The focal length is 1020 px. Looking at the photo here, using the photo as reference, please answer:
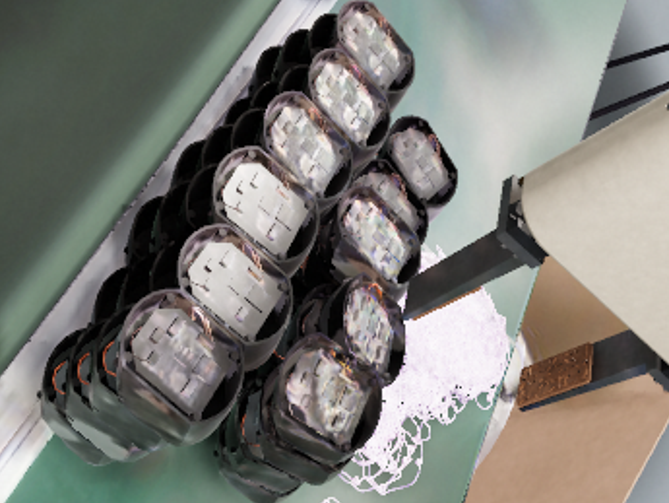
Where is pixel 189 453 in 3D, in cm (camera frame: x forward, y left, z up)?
(72.8, 10.4, -14.4)

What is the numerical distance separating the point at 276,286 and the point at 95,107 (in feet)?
0.72

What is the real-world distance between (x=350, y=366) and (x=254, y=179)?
13.7 centimetres

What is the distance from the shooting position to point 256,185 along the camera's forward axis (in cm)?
67.1

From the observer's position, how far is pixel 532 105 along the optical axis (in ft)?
3.93

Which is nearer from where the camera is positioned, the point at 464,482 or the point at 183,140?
the point at 183,140

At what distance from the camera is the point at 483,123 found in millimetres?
1115

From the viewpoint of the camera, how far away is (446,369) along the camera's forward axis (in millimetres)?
926

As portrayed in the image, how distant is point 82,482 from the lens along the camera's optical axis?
0.67 metres

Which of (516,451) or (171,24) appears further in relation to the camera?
(516,451)

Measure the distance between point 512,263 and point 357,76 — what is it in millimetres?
351

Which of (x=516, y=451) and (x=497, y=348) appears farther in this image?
(x=516, y=451)

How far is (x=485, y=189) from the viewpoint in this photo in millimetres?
1080

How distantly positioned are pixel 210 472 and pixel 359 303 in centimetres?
16.8

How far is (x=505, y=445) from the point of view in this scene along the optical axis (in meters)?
2.04

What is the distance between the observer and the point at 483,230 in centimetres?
105.6

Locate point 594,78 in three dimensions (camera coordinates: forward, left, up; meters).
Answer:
(1.325, -0.339, 0.225)
